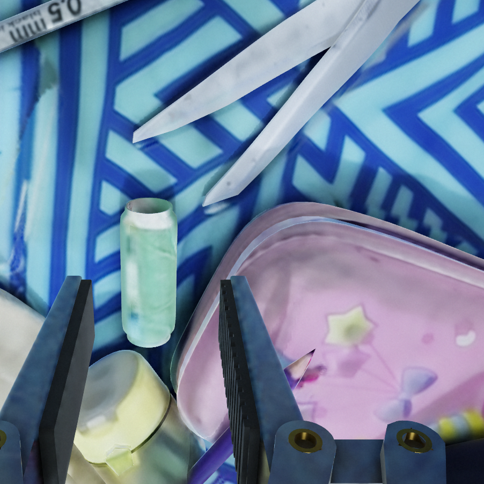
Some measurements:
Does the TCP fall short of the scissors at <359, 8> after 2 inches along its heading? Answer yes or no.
Yes
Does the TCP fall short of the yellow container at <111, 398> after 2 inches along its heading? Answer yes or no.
No
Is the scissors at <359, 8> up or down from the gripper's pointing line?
Up
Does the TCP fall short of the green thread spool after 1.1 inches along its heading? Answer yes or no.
Yes
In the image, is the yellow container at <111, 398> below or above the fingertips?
Below
